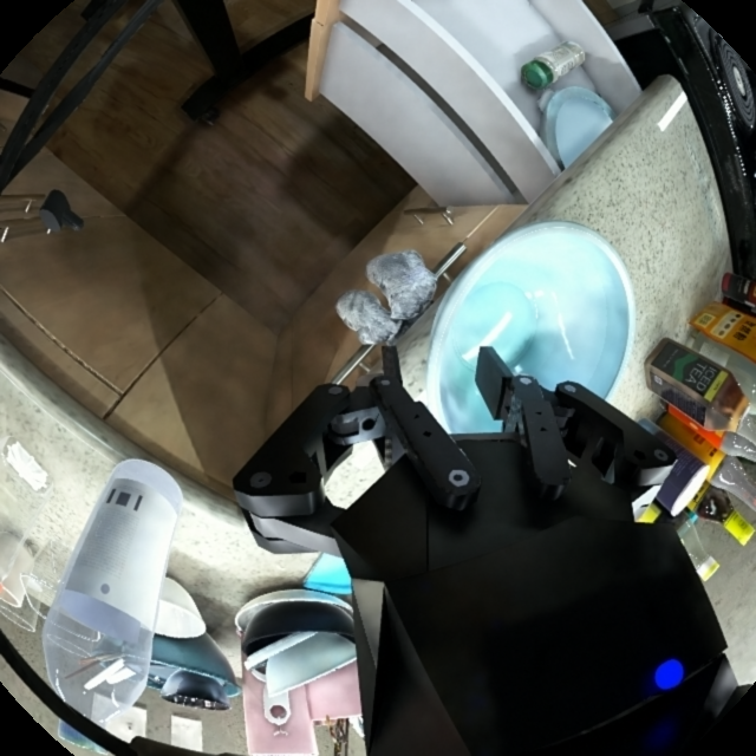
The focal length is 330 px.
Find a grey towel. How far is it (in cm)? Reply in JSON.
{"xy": [402, 277], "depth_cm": 32.9}
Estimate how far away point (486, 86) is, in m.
0.225
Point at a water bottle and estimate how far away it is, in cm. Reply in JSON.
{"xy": [106, 592], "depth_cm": 13.3}
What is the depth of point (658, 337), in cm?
33.8
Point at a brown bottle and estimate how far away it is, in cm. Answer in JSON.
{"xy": [706, 396], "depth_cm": 25.0}
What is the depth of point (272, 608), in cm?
34.3
